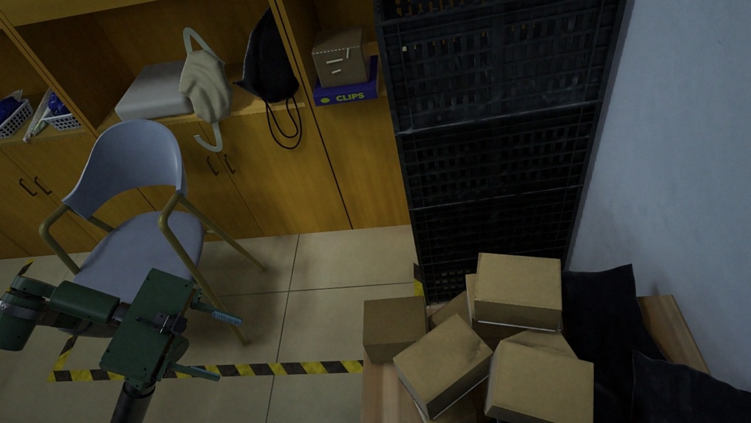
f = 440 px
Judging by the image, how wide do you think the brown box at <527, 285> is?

0.13 metres

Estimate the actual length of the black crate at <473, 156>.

0.51 metres

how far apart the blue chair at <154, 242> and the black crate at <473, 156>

1.15 metres

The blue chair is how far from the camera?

1.56 metres

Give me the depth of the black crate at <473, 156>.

1.41 metres

